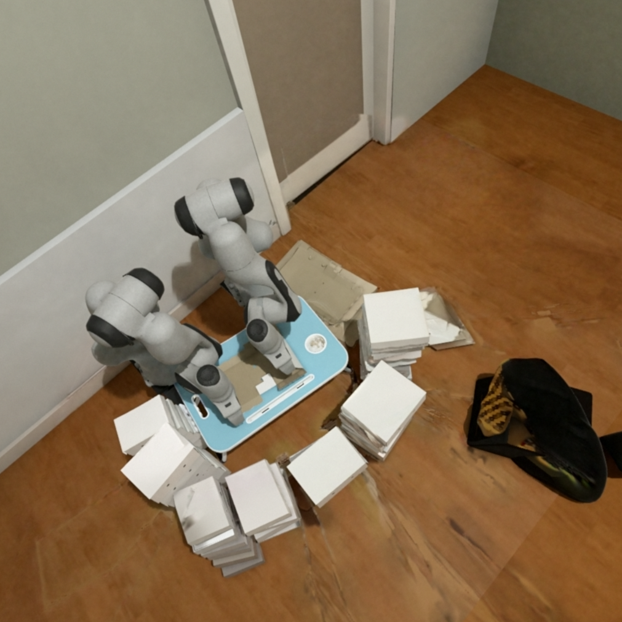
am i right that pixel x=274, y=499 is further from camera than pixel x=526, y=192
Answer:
No.
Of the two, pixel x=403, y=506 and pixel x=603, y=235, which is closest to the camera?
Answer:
Pixel x=403, y=506.
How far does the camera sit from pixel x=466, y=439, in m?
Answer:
~1.74 m.
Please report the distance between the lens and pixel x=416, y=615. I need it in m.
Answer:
~1.50 m.
